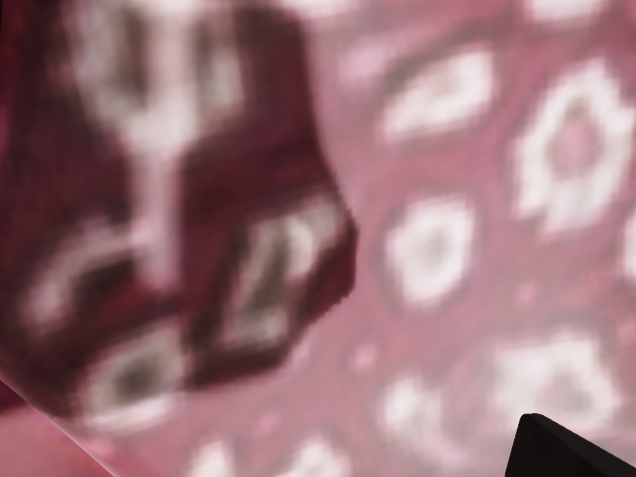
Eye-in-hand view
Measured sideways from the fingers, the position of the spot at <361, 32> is 0.024 m right.
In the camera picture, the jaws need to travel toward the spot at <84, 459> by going down.
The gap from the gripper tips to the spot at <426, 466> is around 0.076 m.
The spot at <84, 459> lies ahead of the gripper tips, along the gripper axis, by 0.027 m.
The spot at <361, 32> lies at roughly 0.132 m from the camera.
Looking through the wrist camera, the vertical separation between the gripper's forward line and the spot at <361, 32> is 0.051 m up.
